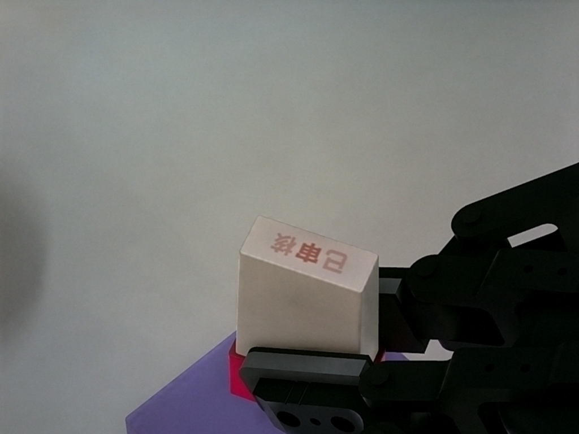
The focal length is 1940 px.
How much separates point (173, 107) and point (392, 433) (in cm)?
25.1

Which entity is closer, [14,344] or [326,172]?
[14,344]

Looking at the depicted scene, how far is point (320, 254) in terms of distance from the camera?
18.33 inches

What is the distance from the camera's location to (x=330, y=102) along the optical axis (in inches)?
26.72

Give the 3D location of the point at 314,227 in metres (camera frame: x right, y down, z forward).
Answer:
(0.008, 0.003, 0.647)

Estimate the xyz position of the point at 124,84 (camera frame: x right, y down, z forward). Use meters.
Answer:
(-0.058, -0.047, 0.683)

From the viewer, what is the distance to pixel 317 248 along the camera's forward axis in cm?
46.7

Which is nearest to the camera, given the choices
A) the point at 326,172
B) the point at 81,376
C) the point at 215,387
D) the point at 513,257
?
the point at 513,257

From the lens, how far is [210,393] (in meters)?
0.532

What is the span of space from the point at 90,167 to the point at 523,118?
0.151 metres

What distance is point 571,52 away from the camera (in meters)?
0.693

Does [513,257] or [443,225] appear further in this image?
[443,225]

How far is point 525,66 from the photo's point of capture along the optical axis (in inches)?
27.11

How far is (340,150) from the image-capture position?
0.666m

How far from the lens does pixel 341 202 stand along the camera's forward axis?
0.653m

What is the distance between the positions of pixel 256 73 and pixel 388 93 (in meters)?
0.047

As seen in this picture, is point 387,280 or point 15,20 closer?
point 387,280

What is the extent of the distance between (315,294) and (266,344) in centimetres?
3.1

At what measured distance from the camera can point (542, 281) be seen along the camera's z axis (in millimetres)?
459

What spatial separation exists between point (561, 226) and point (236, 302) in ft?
0.551

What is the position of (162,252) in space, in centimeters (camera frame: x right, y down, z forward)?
(-4.2, 1.2, 64.1)

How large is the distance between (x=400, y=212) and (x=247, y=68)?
0.082m

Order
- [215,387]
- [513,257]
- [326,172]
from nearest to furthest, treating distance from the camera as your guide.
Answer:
[513,257] < [215,387] < [326,172]
